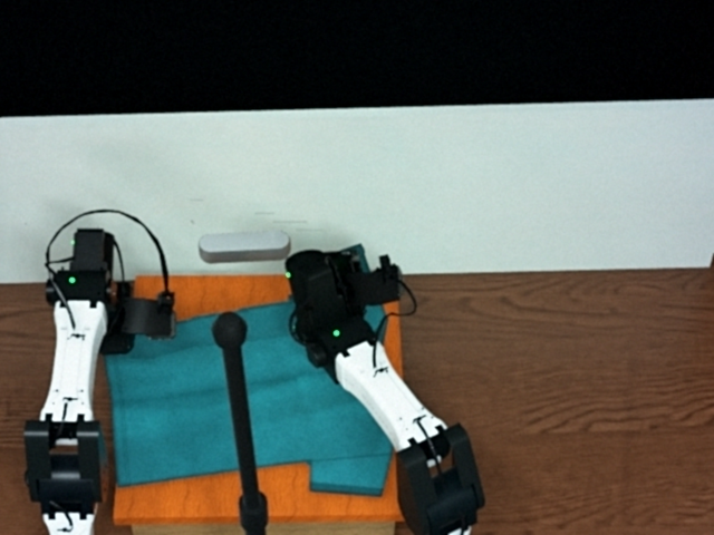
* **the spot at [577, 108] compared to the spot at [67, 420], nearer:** spot at [67, 420]
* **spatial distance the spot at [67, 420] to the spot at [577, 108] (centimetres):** 99
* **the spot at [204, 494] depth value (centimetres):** 221
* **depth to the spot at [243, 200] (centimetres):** 247
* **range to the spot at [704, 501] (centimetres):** 233
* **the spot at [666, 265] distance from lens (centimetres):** 264
